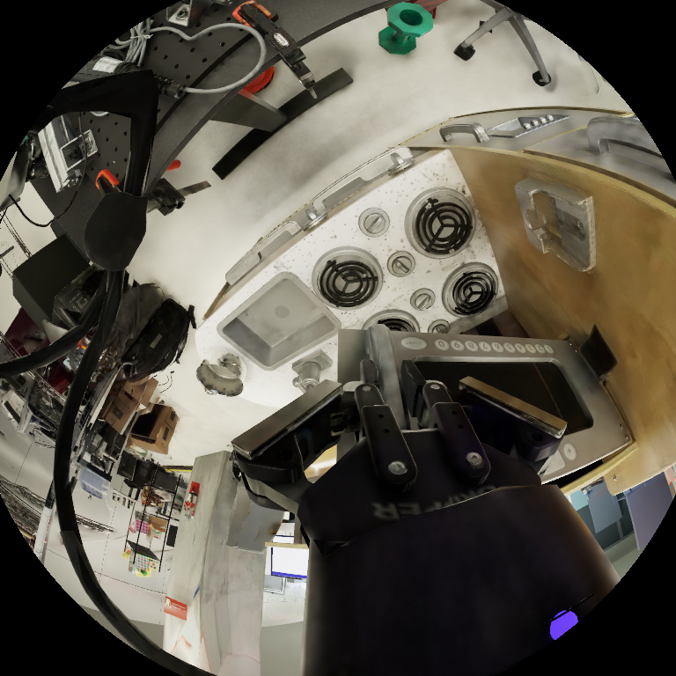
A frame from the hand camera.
The lateral offset of the grey cable at (222, 89) from the gripper fingertips is 14.3 centimetres to the left.
Along where the gripper points, the separation between its tips and the grey cable at (222, 89) is 5.2 centimetres.
In the wrist camera image, the vertical offset of the grey cable at (222, 89) from the gripper's pointing line is 25.3 centimetres up.
